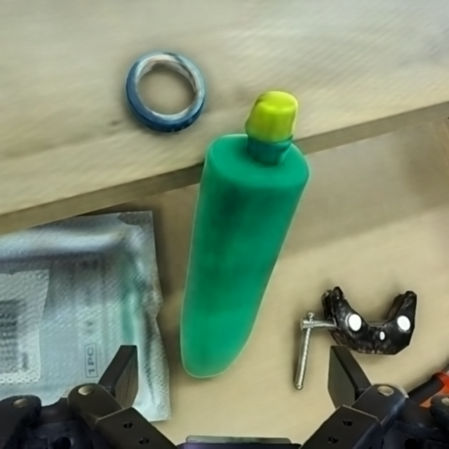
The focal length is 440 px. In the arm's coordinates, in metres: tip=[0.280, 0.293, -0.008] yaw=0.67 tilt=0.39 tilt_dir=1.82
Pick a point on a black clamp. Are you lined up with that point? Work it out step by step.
Black clamp: pixel (394, 338)
Going straight down, the gripper lands at: (209, 344)
Error right in the picture ≈ 0.149 m
Error up in the picture ≈ 0.001 m
Picture right, in the arm's axes = (cos(yaw), sin(yaw)) = (cos(0.67), sin(0.67)) = (0.784, 0.621)
Picture up, in the arm's axes = (-sin(yaw), cos(yaw)) = (-0.621, 0.784)
Move = error right · picture right + error up · picture up = 0.149 · (0.784, 0.621) + 0.001 · (-0.621, 0.784) = (0.116, 0.093) m
Goal = tip + move = (0.280, 0.293) + (0.116, 0.093) = (0.396, 0.386) m
Length of the move = √(0.116² + 0.093²) = 0.149 m
Lined up (within 0.02 m)? 0.149 ≥ 0.02, so no
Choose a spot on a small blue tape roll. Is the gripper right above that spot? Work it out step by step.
Small blue tape roll: pixel (146, 64)
Going straight down, the gripper lands at: (209, 344)
Error right in the picture ≈ -0.043 m
Error up in the picture ≈ 0.131 m
Picture right, in the arm's axes = (cos(yaw), sin(yaw)) = (cos(0.67), sin(0.67)) = (0.784, 0.621)
Picture up, in the arm's axes = (-sin(yaw), cos(yaw)) = (-0.621, 0.784)
Move = error right · picture right + error up · picture up = -0.043 · (0.784, 0.621) + 0.131 · (-0.621, 0.784) = (-0.115, 0.076) m
Goal = tip + move = (0.280, 0.293) + (-0.115, 0.076) = (0.165, 0.369) m
Length of the move = √((-0.115)² + 0.076²) = 0.138 m
Lined up (within 0.02 m)? 0.138 ≥ 0.02, so no
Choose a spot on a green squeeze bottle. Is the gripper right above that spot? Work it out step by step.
Green squeeze bottle: pixel (229, 259)
Going straight down, the gripper lands at: (209, 344)
Error right in the picture ≈ 0.000 m
Error up in the picture ≈ 0.045 m
Picture right, in the arm's axes = (cos(yaw), sin(yaw)) = (cos(0.67), sin(0.67)) = (0.784, 0.621)
Picture up, in the arm's axes = (-sin(yaw), cos(yaw)) = (-0.621, 0.784)
Move = error right · picture right + error up · picture up = 0.000 · (0.784, 0.621) + 0.045 · (-0.621, 0.784) = (-0.028, 0.035) m
Goal = tip + move = (0.280, 0.293) + (-0.028, 0.035) = (0.252, 0.328) m
Length of the move = √((-0.028)² + 0.035²) = 0.045 m
Lined up (within 0.02 m)? 0.045 ≥ 0.02, so no
